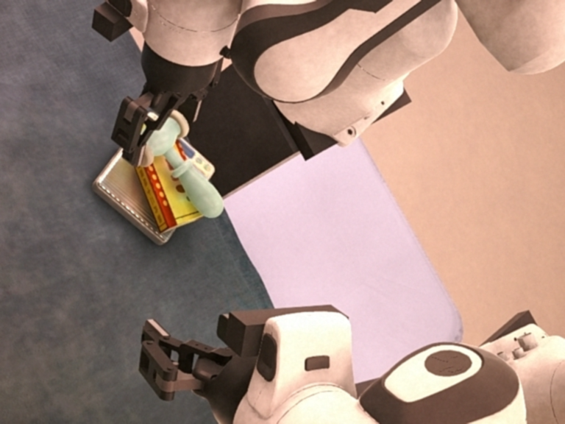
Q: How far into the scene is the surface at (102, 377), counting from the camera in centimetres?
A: 106.1
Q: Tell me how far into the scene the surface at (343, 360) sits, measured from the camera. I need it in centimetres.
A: 74.2
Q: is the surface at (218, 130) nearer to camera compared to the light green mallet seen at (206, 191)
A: no
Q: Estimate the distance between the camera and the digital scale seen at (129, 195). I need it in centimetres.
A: 112.0
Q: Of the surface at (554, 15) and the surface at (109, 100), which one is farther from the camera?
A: surface at (109, 100)
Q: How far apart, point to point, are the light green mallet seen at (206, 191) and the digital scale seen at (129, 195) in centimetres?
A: 8.6
